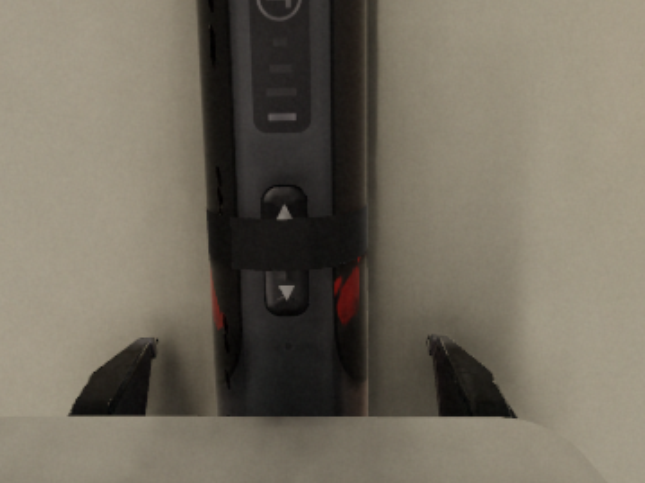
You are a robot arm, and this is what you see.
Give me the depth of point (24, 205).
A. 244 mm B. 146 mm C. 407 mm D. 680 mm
B. 146 mm

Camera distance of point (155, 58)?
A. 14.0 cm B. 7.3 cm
A. 14.0 cm

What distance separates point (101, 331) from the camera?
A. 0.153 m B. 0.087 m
A. 0.153 m

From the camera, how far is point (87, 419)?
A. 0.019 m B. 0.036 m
B. 0.036 m

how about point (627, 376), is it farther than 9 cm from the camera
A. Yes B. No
A. Yes

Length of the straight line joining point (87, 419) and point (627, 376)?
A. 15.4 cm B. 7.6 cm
A. 15.4 cm

